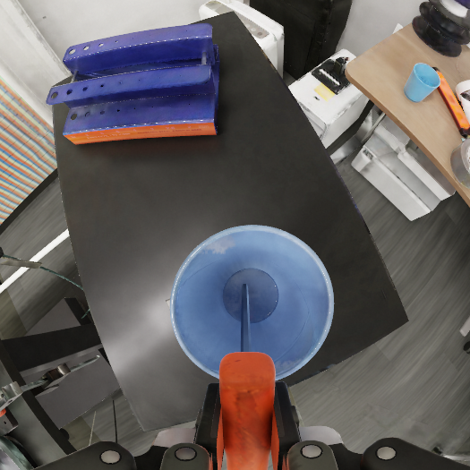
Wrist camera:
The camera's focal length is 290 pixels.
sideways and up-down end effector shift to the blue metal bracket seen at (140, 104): 12.0 centimetres to the left / 20.3 centimetres up.
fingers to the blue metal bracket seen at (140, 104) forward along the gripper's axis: 19.9 centimetres.
